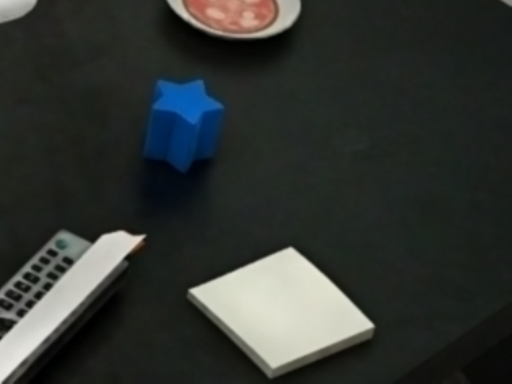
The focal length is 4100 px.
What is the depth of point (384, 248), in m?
2.446
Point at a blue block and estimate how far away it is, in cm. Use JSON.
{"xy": [191, 132], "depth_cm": 245.4}
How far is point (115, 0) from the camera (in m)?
2.605
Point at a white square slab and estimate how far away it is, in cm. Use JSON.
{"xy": [305, 316], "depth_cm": 237.1}
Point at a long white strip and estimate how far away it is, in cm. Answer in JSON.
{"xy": [23, 341], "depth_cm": 229.6}
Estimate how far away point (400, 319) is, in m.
2.397
